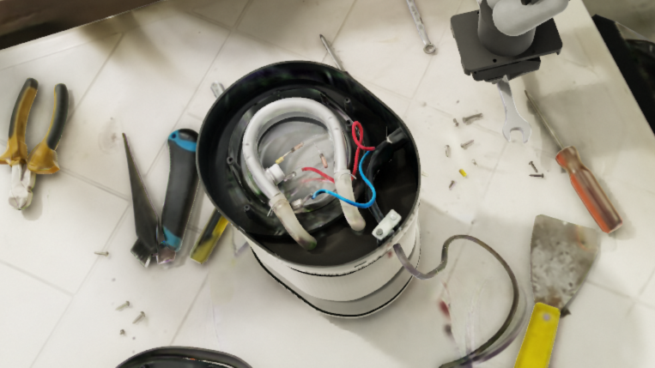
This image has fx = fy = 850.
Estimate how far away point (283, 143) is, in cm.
75.2
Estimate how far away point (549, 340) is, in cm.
87.5
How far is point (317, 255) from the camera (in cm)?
72.5
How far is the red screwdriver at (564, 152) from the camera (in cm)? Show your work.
Actual size ≈ 19.0 cm
Edges: (524, 91), (614, 229)
Size in pixels = √((614 − 524)² + (229 − 91)²) = 165 px
Distance from the camera = focal length × actual size / size in pixels = 850 × 19.0 / 165 = 97.9 cm
